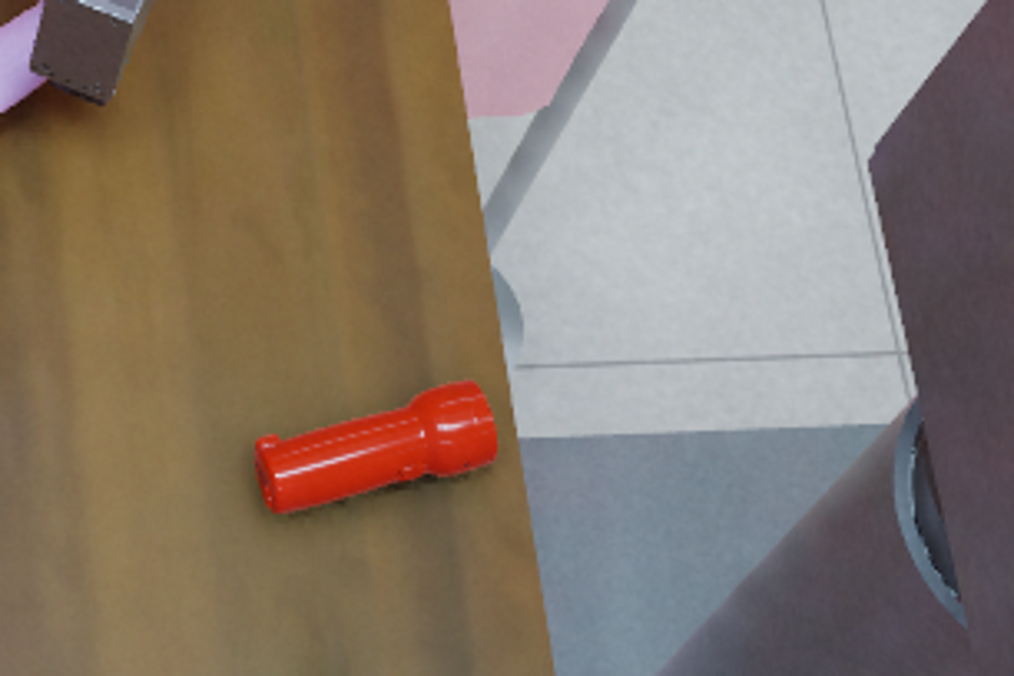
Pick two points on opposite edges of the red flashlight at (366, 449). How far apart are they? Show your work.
True size ≈ 12.2 cm
Opposite edges: (259, 477), (493, 418)
Apparent size = √((493 - 259)² + (477 - 418)²) = 241 px
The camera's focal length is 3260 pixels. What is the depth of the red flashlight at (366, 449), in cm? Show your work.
Distance from the camera = focal length · true size / apparent size = 3260 · 12.2 / 241 = 165.0 cm
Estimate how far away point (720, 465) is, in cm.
206.1
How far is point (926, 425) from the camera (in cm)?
134.5
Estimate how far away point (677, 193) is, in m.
2.63
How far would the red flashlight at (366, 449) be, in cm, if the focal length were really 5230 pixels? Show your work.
Distance from the camera = focal length · true size / apparent size = 5230 · 12.2 / 241 = 264.8 cm
